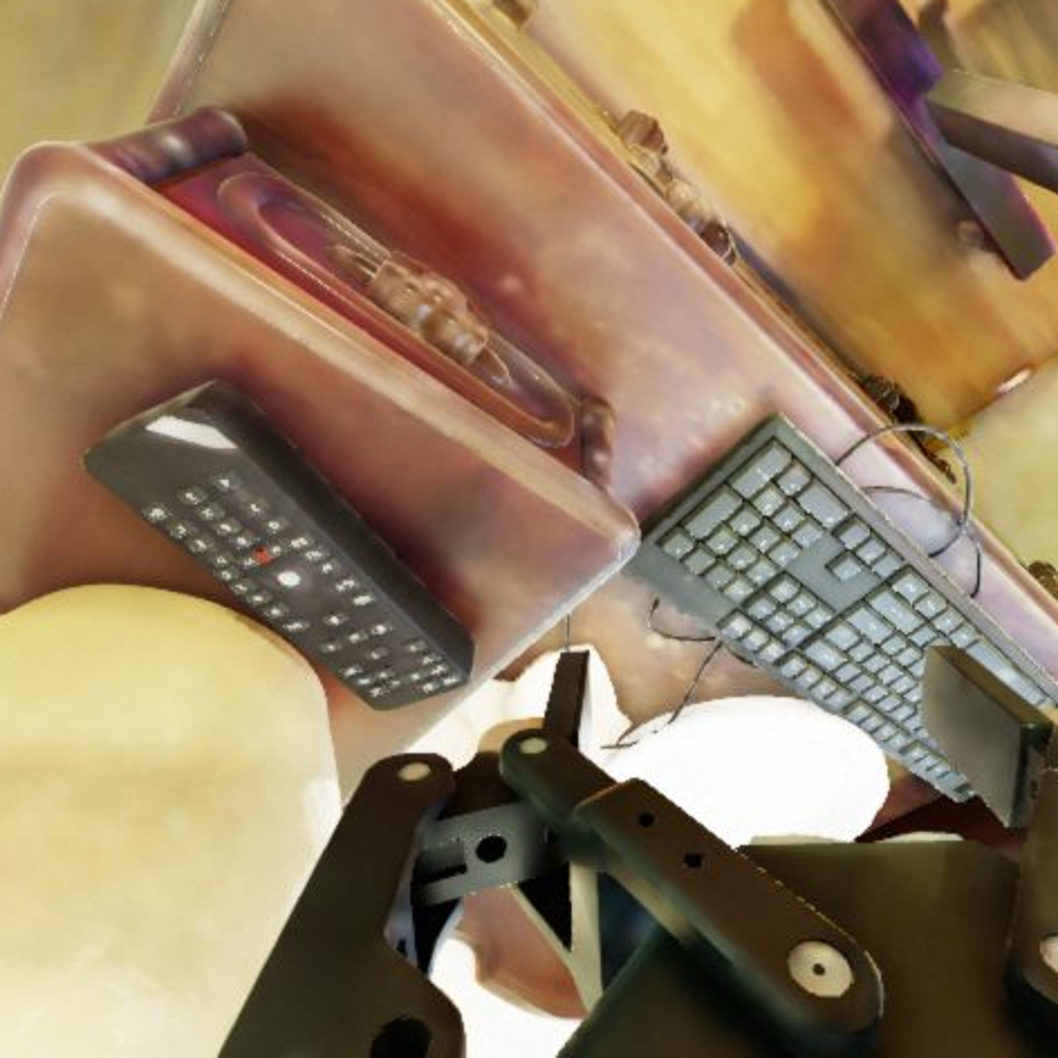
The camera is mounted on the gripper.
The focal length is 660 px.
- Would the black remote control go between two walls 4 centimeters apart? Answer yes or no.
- no
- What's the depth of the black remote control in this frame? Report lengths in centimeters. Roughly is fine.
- 28 centimeters
